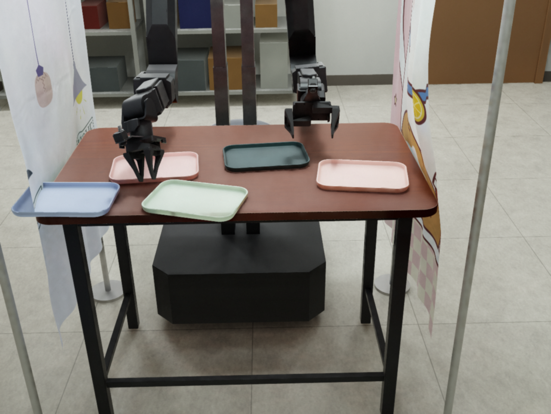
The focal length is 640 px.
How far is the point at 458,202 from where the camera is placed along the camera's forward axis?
3171 mm

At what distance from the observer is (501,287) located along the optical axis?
99.33 inches

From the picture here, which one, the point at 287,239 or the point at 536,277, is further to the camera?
the point at 536,277

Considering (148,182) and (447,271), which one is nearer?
(148,182)

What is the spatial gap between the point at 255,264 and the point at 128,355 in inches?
21.06

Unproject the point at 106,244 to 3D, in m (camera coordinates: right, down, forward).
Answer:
(-0.750, 0.166, 2.857)

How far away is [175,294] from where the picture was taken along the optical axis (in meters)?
2.22

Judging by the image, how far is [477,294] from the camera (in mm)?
2487

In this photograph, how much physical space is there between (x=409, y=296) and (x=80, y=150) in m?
1.34

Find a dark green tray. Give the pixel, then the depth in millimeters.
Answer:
(240,163), 1789 millimeters

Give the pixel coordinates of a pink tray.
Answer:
(372, 171)

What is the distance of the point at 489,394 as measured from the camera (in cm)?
201.4

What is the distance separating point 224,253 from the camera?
229.7 centimetres

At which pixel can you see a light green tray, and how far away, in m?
(208, 198), 1.602 m

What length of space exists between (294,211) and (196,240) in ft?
2.99

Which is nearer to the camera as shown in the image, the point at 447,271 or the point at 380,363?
the point at 380,363

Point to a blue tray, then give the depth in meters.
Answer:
(94,206), 1.573 meters

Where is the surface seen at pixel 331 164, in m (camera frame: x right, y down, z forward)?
(0.155, -0.117, 1.774)

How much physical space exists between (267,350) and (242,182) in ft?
2.52

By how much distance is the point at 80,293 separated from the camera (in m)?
1.70

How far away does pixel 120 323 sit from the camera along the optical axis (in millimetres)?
2099
